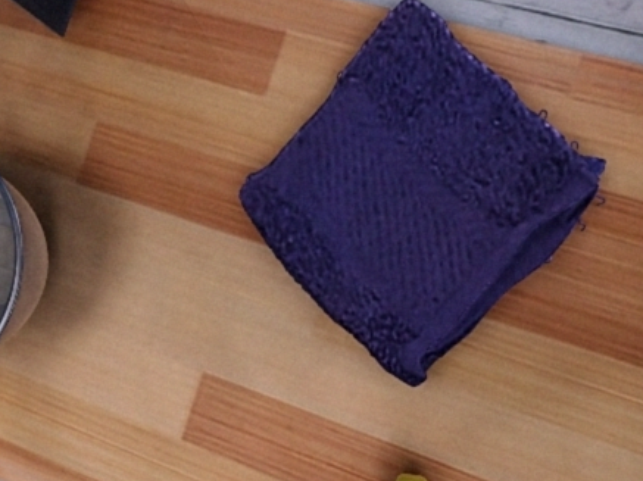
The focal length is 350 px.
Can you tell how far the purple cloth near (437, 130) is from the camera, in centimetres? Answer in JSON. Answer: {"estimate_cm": 13.3}
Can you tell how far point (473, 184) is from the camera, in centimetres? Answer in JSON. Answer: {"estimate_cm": 12.6}
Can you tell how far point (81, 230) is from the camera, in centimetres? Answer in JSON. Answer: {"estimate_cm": 17.6}
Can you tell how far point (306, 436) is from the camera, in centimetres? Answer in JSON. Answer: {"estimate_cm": 13.9}
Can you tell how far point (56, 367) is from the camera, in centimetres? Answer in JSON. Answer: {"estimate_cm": 17.0}
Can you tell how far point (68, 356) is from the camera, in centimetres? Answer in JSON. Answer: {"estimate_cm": 16.9}
